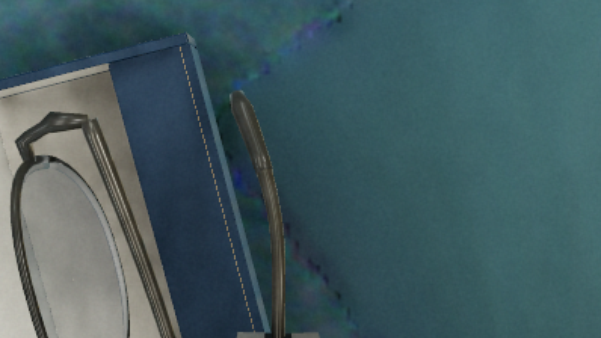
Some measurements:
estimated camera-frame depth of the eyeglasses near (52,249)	188 millimeters
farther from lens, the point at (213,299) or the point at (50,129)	the point at (213,299)
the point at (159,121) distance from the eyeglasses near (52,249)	36 millimeters
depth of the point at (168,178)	206 millimeters
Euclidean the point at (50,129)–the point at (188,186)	36 millimeters
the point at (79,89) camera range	231 millimeters
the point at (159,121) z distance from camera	205 millimeters
